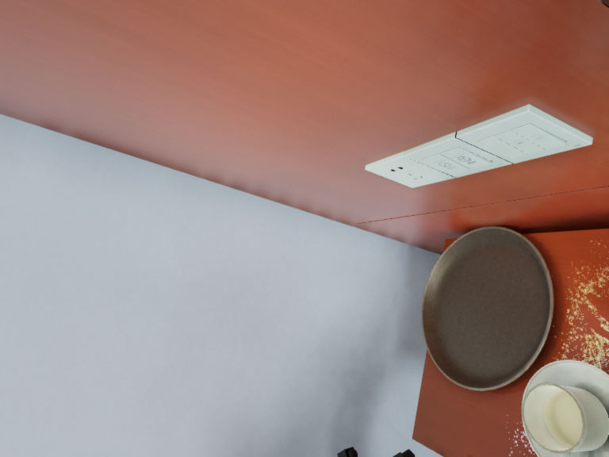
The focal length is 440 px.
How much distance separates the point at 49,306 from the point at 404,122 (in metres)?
0.687

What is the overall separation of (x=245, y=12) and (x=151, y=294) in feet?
2.101

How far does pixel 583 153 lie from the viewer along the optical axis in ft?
1.455

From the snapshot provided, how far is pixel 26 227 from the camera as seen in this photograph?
2.542 feet

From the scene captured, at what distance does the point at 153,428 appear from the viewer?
0.837 m

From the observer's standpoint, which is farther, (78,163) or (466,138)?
(78,163)

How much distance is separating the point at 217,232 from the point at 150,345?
253 millimetres

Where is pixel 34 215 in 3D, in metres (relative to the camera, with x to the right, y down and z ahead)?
(-0.478, -0.023, 0.781)

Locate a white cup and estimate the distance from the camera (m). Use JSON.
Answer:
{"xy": [576, 418], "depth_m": 0.504}

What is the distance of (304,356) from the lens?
974 millimetres

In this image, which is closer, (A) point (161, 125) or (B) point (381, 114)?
(B) point (381, 114)

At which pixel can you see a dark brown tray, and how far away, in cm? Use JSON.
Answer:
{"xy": [503, 289], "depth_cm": 73.3}

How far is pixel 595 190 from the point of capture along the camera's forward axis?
0.527 meters

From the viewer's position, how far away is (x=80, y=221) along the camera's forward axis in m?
0.810

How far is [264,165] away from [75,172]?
0.367m

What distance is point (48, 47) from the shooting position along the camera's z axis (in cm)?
47.5

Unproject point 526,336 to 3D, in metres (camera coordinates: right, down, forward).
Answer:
(0.338, 0.165, 0.672)

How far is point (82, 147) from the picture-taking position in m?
0.820

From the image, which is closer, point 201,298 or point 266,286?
point 201,298
